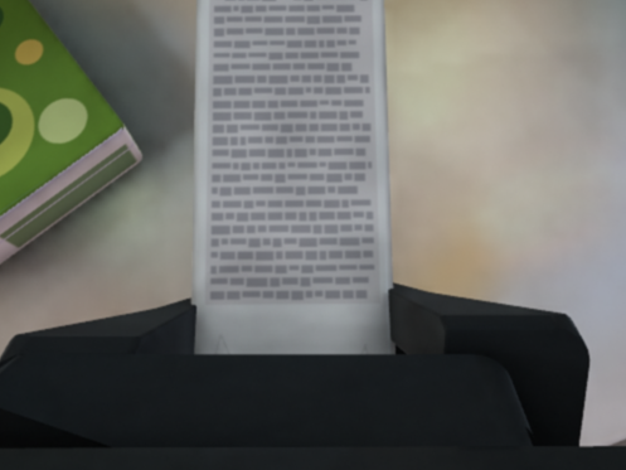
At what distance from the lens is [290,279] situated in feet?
0.60

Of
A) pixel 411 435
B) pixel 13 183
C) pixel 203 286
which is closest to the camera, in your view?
pixel 411 435

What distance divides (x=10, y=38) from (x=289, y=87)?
117 mm

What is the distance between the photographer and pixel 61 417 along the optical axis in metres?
0.12

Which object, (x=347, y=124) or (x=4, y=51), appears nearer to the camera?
(x=347, y=124)

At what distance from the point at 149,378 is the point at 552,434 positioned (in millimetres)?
58

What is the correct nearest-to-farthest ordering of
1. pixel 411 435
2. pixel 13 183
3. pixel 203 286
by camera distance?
pixel 411 435 → pixel 203 286 → pixel 13 183

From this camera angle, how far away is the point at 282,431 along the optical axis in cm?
11.8

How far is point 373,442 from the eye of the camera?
113mm

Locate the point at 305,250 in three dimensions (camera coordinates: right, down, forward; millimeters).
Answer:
(-1, 3, 185)

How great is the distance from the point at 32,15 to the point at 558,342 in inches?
7.78

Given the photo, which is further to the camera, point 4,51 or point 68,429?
point 4,51

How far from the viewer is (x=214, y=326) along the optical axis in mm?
181

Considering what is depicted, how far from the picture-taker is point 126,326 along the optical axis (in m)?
0.15

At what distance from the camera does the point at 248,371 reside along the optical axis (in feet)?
0.42

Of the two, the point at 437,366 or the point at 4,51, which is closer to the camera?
the point at 437,366

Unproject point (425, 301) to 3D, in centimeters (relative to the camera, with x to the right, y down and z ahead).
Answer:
(1.8, 1.1, 15.6)

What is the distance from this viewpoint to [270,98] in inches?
7.53

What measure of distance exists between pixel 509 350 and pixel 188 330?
6.4 cm

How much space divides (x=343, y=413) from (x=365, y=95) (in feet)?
0.29

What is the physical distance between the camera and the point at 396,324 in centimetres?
17.5

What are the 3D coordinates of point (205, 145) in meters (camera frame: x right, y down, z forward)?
(-0.021, -0.018, 0.189)

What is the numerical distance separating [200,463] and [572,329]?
0.184 feet
